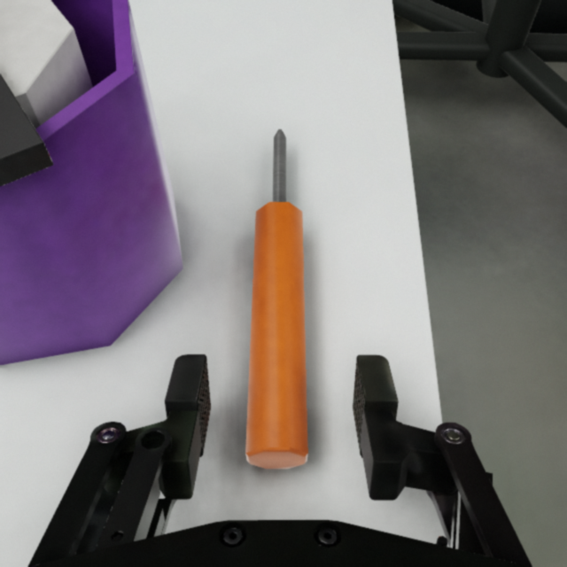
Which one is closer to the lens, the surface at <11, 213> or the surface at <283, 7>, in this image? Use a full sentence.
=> Measured from the camera, the closer of the surface at <11, 213> and the surface at <283, 7> is the surface at <11, 213>.
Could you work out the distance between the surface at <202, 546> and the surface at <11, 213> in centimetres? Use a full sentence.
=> The Euclidean distance from the surface at <202, 546> to the surface at <11, 213> measures 7.9 cm.
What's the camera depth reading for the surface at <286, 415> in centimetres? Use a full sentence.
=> From the lens, the surface at <286, 415> is about 14.2 cm away.
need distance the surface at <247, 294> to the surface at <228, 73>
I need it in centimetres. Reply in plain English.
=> Straight-line distance, the surface at <247, 294> to the surface at <228, 73>: 12.2 cm.
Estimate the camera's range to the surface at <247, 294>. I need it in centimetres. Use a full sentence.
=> Along the camera's viewing axis, the surface at <247, 294> is 18.3 cm out.
